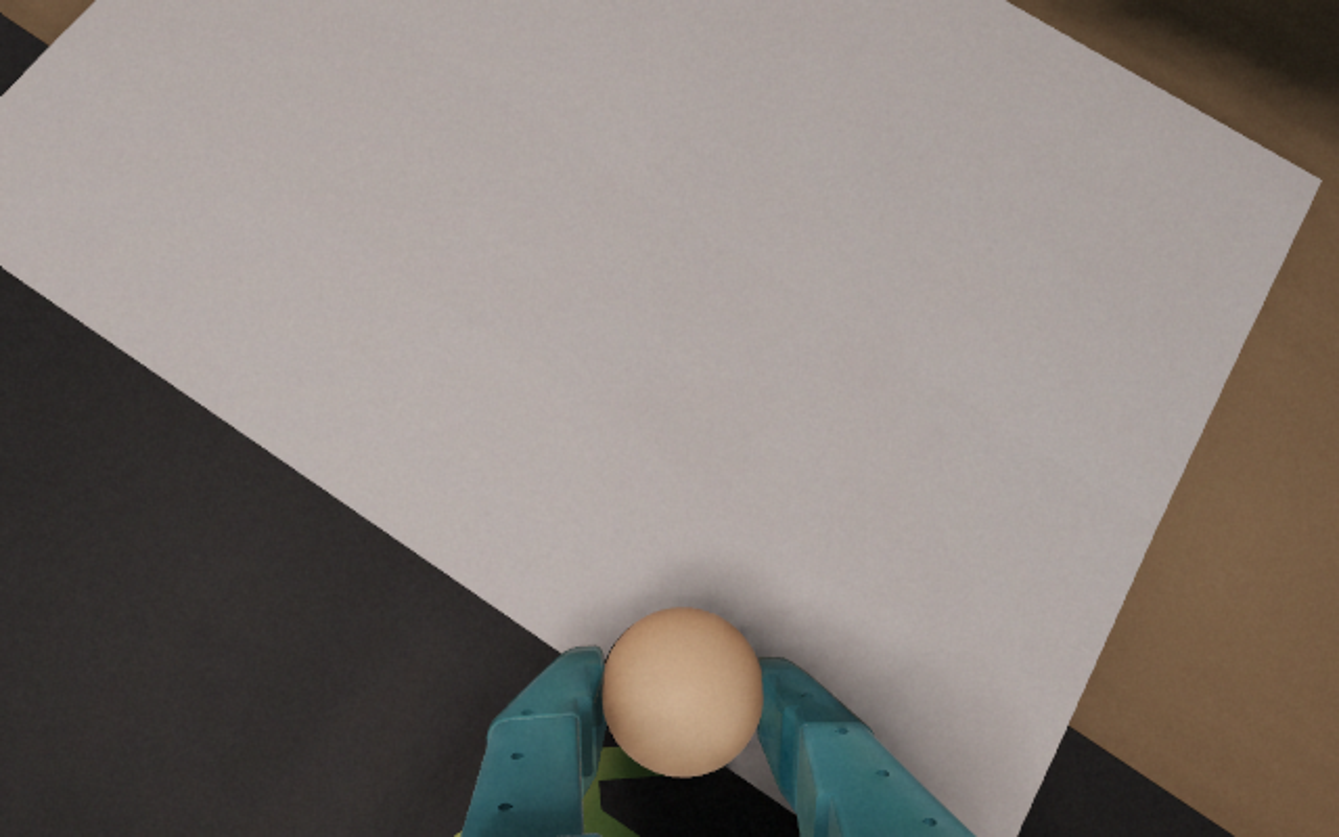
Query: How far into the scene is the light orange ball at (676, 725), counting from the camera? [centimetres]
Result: I'd estimate 13 cm.
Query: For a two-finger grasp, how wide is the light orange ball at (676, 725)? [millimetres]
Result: 24 mm or so.
